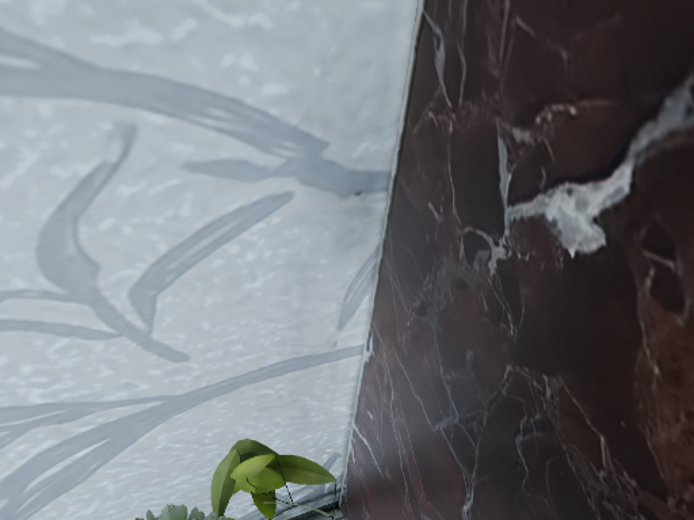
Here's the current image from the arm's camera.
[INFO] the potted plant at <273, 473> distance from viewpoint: 28.9 centimetres.
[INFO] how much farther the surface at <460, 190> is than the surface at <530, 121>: 5.3 centimetres.
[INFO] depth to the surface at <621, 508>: 18.7 centimetres.
